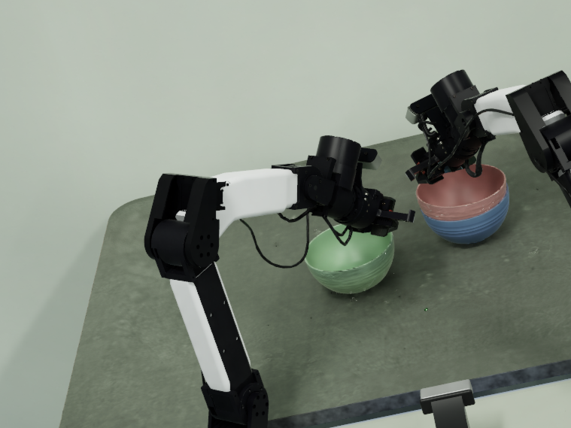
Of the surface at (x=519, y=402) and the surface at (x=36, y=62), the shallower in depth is the surface at (x=519, y=402).
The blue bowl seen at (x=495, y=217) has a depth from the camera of 2.89m.
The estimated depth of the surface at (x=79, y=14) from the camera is 3.21m.
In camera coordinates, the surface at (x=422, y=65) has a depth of 3.24m.
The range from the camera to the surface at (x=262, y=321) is 2.92m.
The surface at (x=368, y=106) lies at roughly 3.28m from the camera.
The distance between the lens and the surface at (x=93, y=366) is 2.95m.
